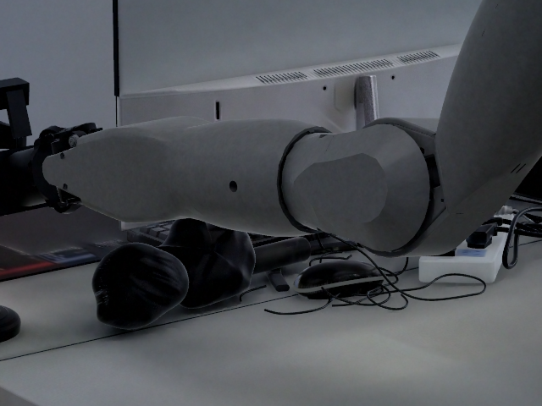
Of the two, the spot at pixel [494, 112] and the spot at pixel [177, 370], the farther is the spot at pixel [177, 370].
In the real scene, the spot at pixel [177, 370] and the thin black cord at [389, 292] are separated by 1 ft, point to point.
The thin black cord at [389, 292] is at a depth of 8 ft.
Going straight from the spot at pixel [76, 205] to the spot at pixel [234, 131] covers 1 ft.
The distance between the lens and the spot at pixel [427, 311] is 8 ft.
The photo places the spot at pixel [76, 205] at a depth of 7 ft.
Judging by eye, the spot at pixel [234, 131] is 7 ft from the camera.
Measured from the camera, the spot at pixel [165, 43] is 9 ft away.
